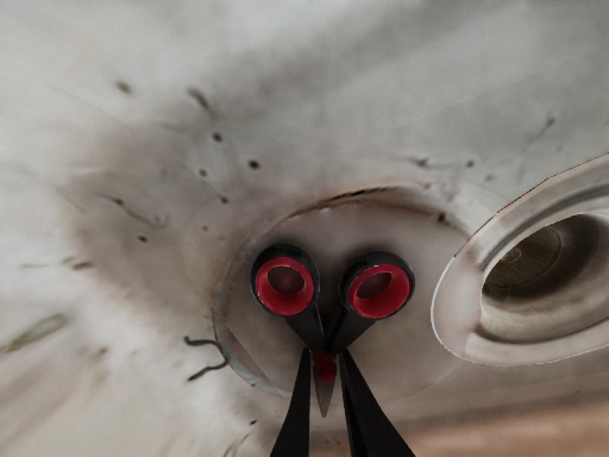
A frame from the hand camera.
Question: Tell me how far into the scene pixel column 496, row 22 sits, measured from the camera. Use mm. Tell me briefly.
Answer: About 46 mm from the camera.

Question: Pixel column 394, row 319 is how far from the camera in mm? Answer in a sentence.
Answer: Pixel column 394, row 319 sits about 96 mm away.

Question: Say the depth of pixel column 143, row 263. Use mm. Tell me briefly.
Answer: 77 mm, roughly.

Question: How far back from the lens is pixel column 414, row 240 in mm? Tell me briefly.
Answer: About 76 mm from the camera.

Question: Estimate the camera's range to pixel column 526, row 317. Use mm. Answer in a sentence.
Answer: Pixel column 526, row 317 sits about 111 mm away.

